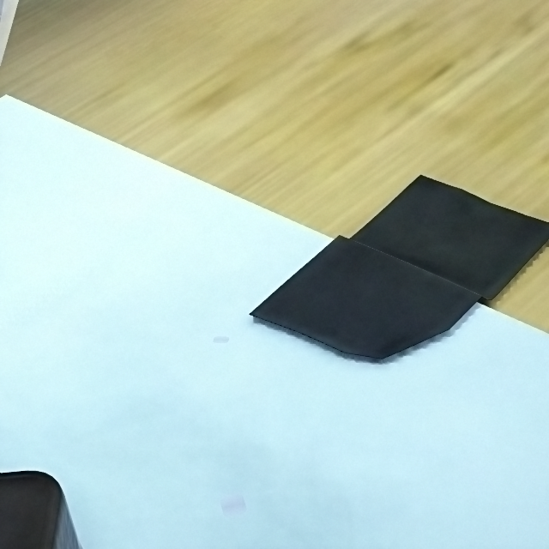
Estimate the camera's range to the black tape at (397, 261). Tell me briefly.
Looks like 44.6 centimeters.
Estimate the camera's range to the surface at (48, 60). Tell me briefly.
Looks like 56.6 centimeters.
Estimate the camera's range to the surface at (55, 46). Tell me briefly.
Looks like 57.3 centimeters.
Estimate the camera's range to the surface at (238, 3). Tell me briefly.
Looks like 58.2 centimeters.
